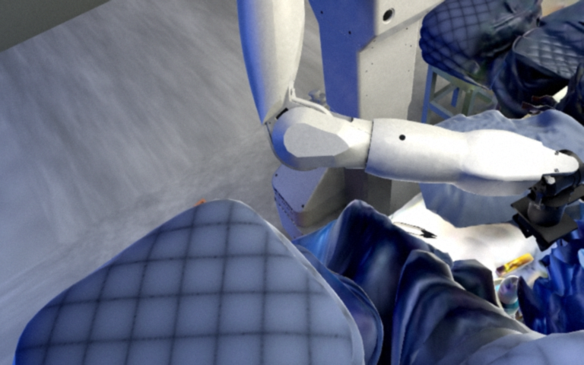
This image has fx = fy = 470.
Q1. Camera-to-long yellow block seen at (522, 261) range?
A1. about 100.8cm

Q2. How much more distant from the viewpoint is the spot at pixel (323, 227) than the spot at pixel (119, 256)?
A2. about 31.7cm

Q3. Can you measure the long yellow block seen at (522, 261) to the spot at pixel (414, 158)?
A3. about 43.3cm

